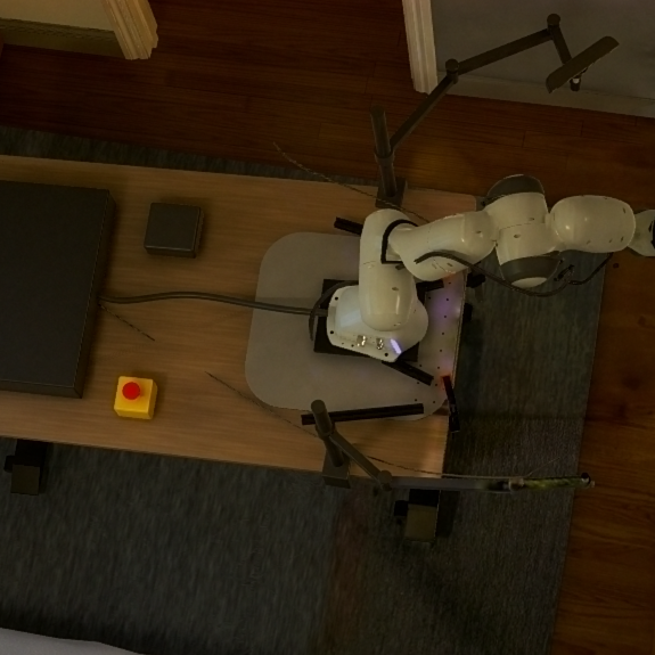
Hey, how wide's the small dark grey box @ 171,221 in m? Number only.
0.12
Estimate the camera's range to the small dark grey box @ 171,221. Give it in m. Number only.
4.28
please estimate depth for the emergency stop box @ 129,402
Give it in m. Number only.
4.17
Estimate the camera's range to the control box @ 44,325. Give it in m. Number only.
4.22
